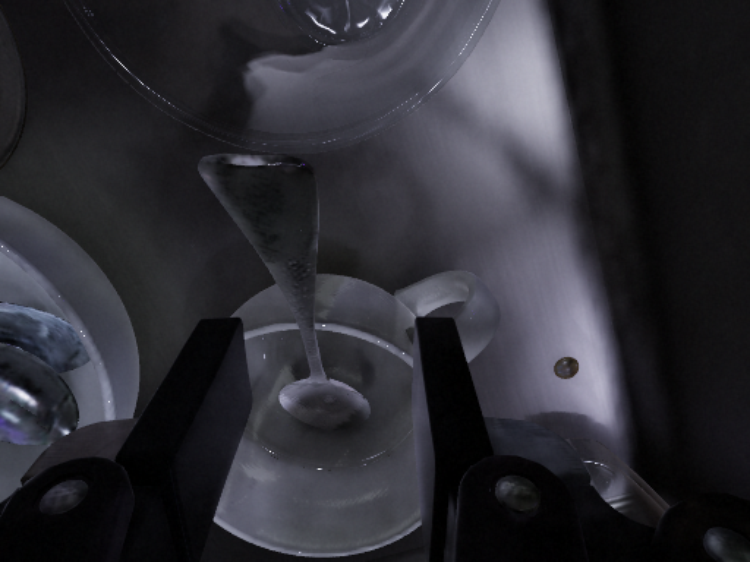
Q: Would point column 724, row 107 remain out ahead of the end effector after it moves 90 millimeters forward? True or false?
A: False.
Q: The metal spoon located at column 270, row 211 — how much sideways and how much up or down to line up, in millimeters?
A: left 13 / up 26
Q: Find the left/right offset of point column 613, row 270 relative to the tips of the gripper. Use millimeters.
A: right 120
Q: lateral delta fingertips to point column 724, row 107
Use millimeters.
A: right 104
